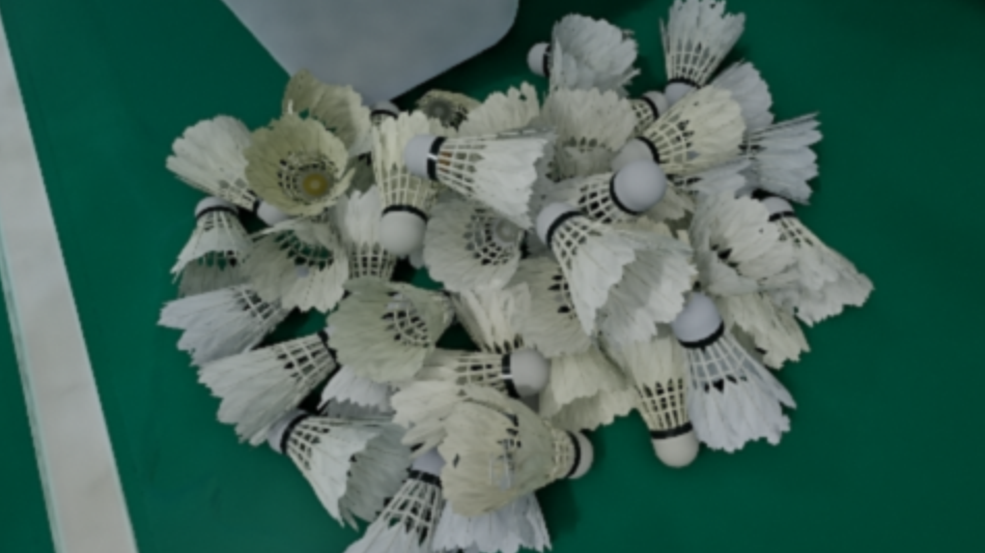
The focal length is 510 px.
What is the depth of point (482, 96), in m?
0.42
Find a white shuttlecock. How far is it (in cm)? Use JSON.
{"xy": [631, 255], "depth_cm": 21.9}
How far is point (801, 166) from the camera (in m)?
0.33
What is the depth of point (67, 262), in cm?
38.1
